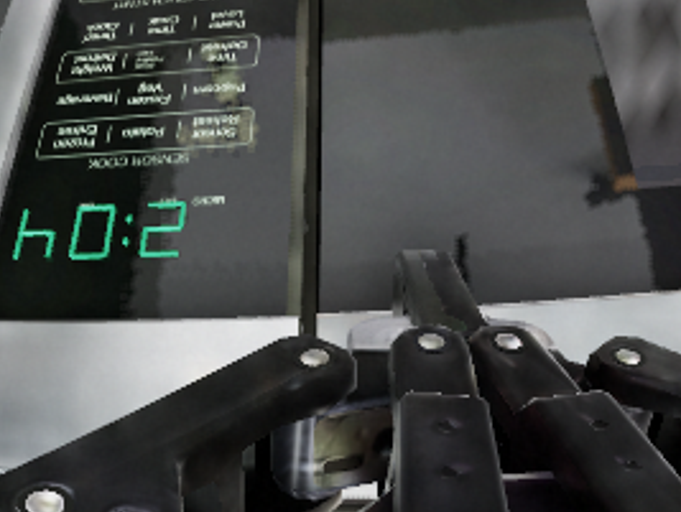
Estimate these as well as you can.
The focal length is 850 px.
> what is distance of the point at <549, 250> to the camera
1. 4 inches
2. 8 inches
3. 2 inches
2
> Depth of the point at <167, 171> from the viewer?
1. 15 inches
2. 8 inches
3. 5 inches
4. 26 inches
2
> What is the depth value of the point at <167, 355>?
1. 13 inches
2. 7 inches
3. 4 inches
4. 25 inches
2
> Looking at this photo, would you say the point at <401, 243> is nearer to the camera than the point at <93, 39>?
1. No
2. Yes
2
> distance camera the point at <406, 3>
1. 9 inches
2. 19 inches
1
